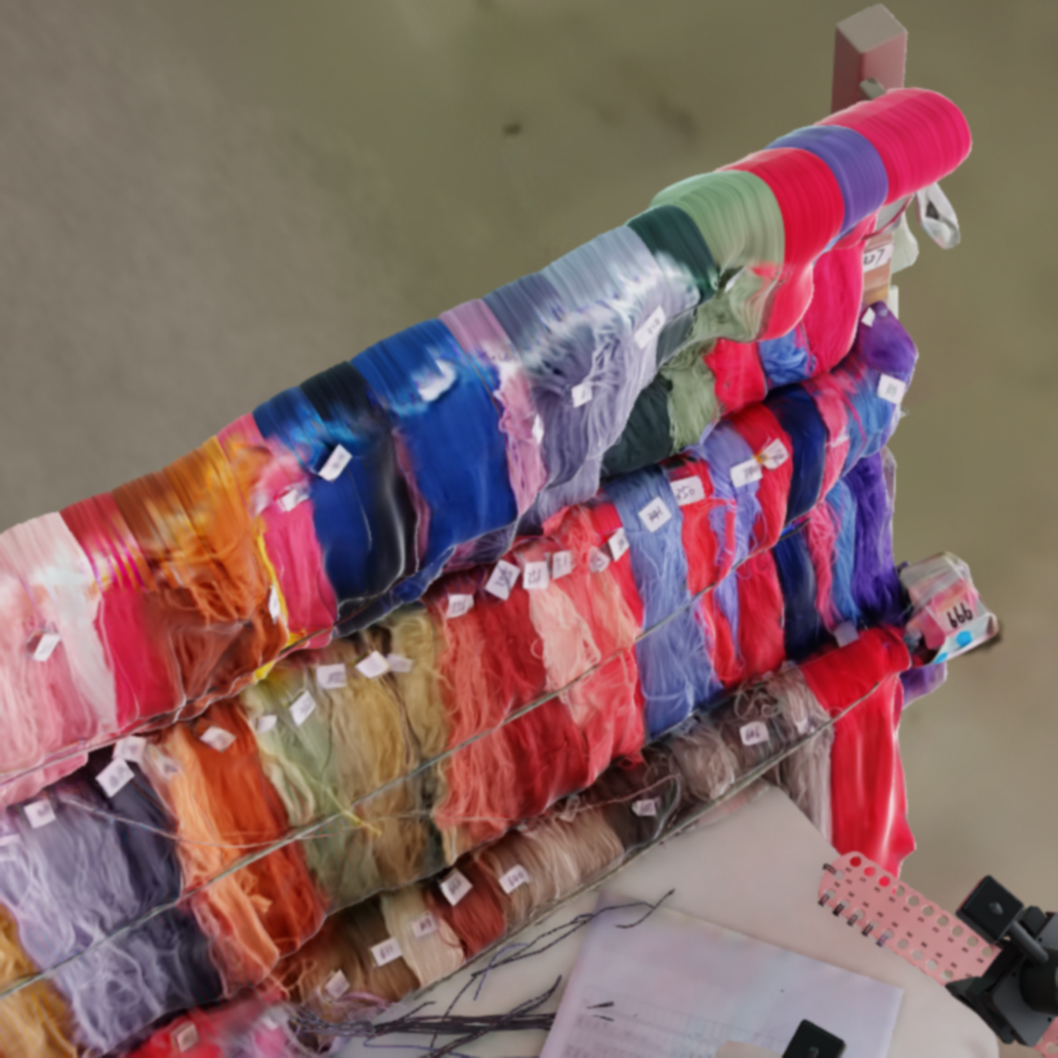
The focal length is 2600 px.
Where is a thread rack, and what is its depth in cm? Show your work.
Location: (864, 37)
Edges: (833, 57), (905, 62)
Apparent span = √((905 - 833)² + (62 - 57)²) = 72 px
Actual span ≈ 5.6 cm
Distance from the camera = focal length · actual span / apparent span = 2600 · 5.6 / 72 = 202.2 cm
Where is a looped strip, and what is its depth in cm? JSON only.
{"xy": [936, 215], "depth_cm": 218.5}
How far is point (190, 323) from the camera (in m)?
3.954
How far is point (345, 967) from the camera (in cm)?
232.9
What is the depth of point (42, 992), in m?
2.163
